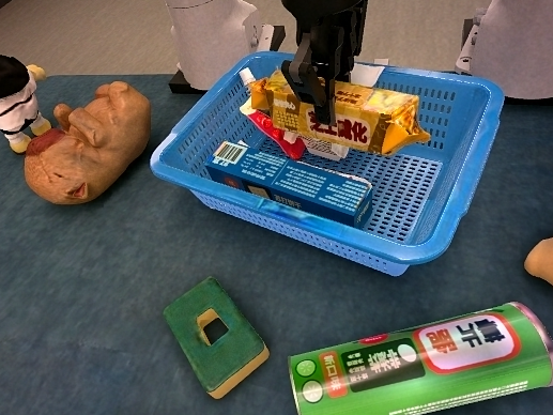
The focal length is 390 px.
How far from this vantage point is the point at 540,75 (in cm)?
52.3

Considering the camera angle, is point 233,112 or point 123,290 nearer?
point 123,290

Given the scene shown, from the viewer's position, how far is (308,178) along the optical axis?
1.470 ft

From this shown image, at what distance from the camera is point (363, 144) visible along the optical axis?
16.65 inches

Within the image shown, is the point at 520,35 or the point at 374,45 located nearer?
the point at 520,35

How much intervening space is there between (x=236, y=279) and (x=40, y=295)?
0.266 metres

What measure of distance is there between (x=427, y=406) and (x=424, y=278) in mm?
147

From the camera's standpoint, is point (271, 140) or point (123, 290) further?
point (271, 140)

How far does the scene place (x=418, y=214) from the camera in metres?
0.476

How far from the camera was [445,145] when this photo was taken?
51.1 centimetres

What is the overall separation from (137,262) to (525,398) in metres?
0.440

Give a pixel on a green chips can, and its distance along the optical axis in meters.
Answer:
(414, 355), 0.317 meters

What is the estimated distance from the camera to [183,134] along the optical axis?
1.621 feet

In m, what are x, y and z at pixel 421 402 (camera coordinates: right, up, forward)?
(0.113, -0.152, 0.310)

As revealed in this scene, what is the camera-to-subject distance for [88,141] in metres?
0.551

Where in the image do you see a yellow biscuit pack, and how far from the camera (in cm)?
(386, 122), 37.8 cm

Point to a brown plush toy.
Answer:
(113,118)

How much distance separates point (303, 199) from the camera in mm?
434

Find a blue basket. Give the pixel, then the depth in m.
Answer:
(481, 102), 0.446 m

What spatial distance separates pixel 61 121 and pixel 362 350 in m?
0.539

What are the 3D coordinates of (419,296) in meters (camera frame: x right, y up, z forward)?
(0.150, -0.094, 0.417)
